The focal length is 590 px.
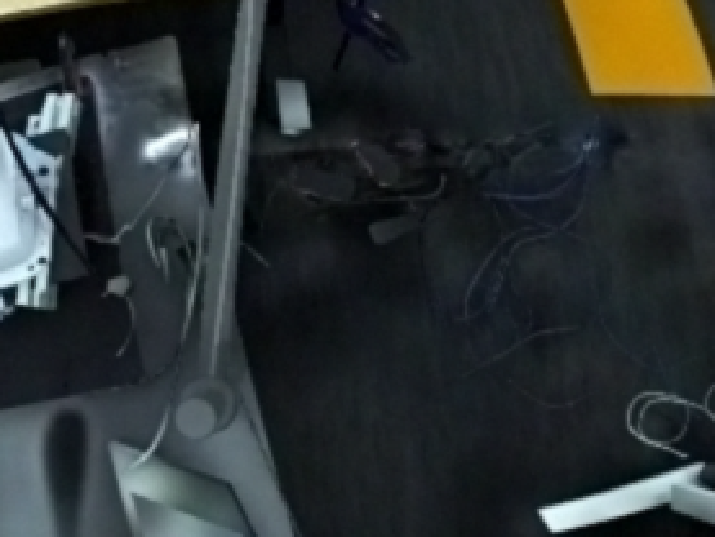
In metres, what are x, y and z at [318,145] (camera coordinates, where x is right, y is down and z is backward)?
(-0.103, -0.330, -1.570)

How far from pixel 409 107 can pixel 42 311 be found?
1.186 meters

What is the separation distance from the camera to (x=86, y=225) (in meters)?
0.752

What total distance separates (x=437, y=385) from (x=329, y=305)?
0.357 metres

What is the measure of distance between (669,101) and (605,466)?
47.59 inches

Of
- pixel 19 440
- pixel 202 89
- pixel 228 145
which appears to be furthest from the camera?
pixel 202 89

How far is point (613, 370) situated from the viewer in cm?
162.6

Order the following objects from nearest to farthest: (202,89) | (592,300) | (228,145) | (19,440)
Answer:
(228,145) < (19,440) < (202,89) < (592,300)

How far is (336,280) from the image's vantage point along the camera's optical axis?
1.531m

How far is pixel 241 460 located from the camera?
0.752 m

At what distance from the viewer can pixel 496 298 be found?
1594 millimetres

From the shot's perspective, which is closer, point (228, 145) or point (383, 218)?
point (228, 145)

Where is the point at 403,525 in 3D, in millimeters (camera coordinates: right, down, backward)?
(131, 683, -1476)

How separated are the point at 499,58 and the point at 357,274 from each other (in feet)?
2.635

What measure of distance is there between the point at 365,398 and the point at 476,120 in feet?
2.763

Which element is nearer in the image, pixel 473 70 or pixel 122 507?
pixel 122 507

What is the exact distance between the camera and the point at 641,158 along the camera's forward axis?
173.5 cm

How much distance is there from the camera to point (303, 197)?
1545 mm

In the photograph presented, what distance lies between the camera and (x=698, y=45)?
6.078ft

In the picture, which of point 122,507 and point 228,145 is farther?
point 122,507

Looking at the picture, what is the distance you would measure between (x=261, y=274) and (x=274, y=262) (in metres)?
0.047

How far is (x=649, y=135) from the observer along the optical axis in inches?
69.02

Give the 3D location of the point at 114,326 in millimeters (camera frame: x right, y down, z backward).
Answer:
(-321, 79, -739)
